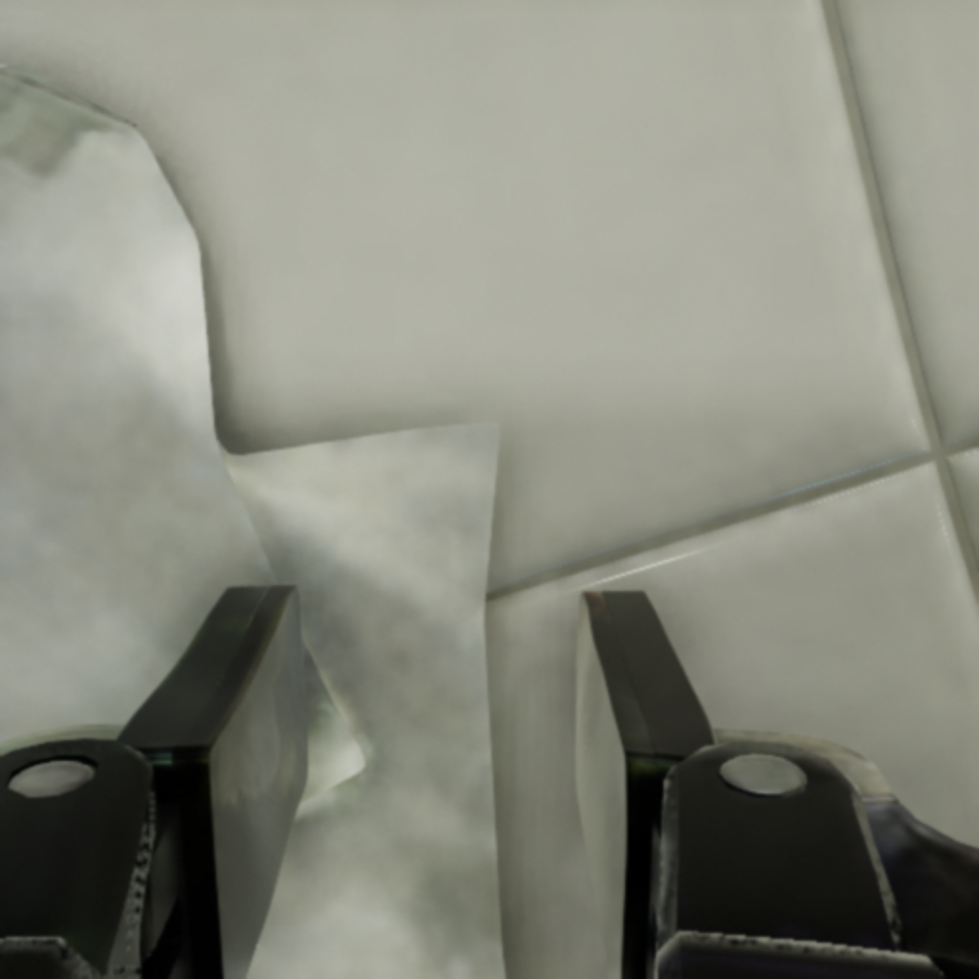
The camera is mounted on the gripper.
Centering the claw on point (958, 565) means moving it 56 millimeters right and 9 millimeters up.
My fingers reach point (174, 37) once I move 25 millimeters left, 63 millimeters up and 11 millimeters forward.
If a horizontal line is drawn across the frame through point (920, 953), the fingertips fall above it.
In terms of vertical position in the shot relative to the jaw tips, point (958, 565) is further up.
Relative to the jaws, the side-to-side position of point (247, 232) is 19 millimeters left.
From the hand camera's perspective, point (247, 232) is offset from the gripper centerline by 44 millimeters up.
